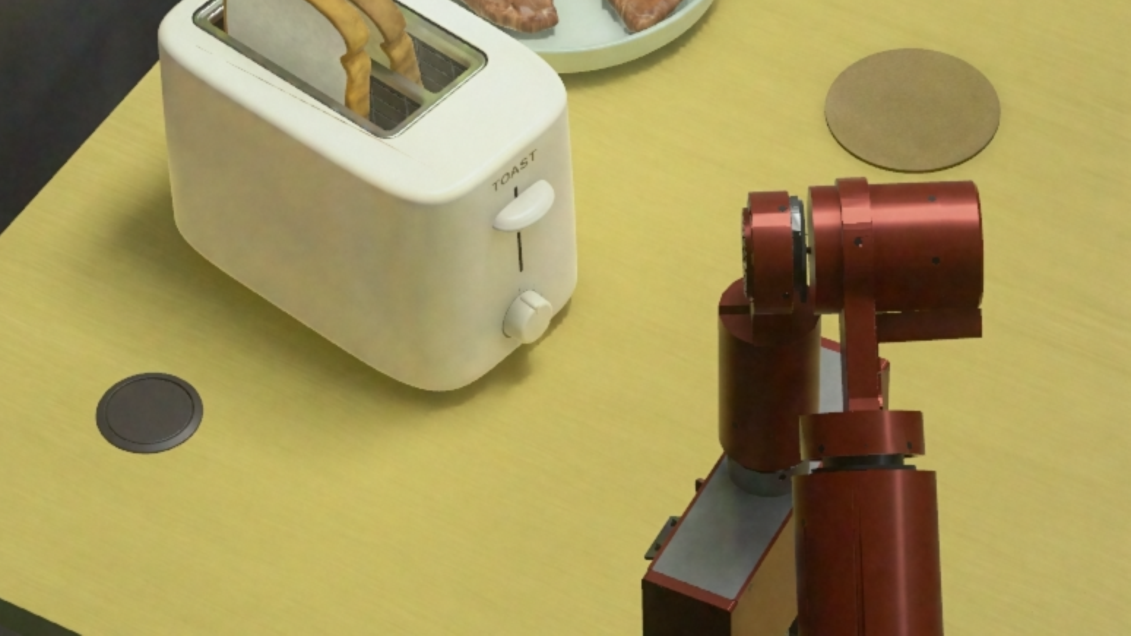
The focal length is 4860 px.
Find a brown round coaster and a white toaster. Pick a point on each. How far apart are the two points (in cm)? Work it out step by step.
Brown round coaster: at (918, 122), depth ≈ 277.8 cm
White toaster: at (418, 237), depth ≈ 255.4 cm
Gap in the image plane ≈ 29.3 cm
Depth gap = 277.8 - 255.4 = 22.4 cm
Straight-line distance = √(gap in the image plane² + depth gap²) = √(29.3² + 22.4²) = 36.9 cm
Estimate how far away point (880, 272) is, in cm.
200.1
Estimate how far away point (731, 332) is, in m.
2.04
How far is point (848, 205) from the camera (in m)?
2.00
